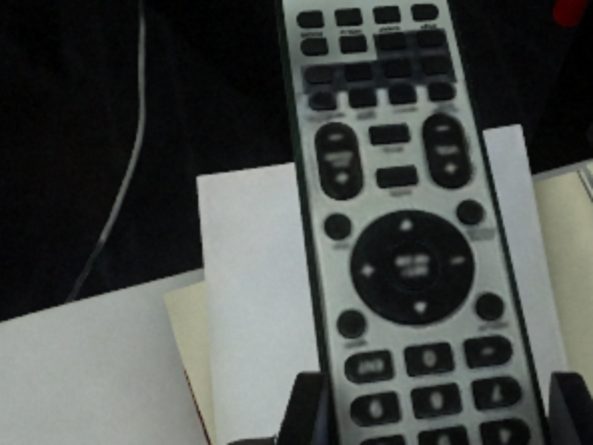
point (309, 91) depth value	8.3 inches
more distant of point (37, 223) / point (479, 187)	Point (37, 223)
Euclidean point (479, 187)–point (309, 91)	2.0 inches
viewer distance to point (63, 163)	50.7 inches
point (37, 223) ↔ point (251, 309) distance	39.0 inches
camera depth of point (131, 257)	47.7 inches
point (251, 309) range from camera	12.7 inches
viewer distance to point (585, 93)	24.7 inches
